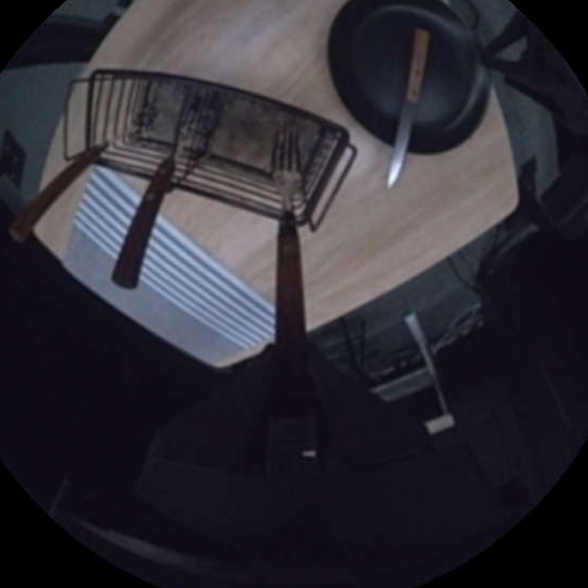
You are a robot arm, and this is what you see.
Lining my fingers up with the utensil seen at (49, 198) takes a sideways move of 6 inches to the left.
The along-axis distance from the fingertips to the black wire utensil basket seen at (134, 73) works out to 2 inches.
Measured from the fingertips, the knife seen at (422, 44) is 13 inches away.
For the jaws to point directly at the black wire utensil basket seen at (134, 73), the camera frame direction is up.
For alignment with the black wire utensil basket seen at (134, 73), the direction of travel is left.
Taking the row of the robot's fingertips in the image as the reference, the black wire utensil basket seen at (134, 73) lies above it.
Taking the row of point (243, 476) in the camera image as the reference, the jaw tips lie above it.
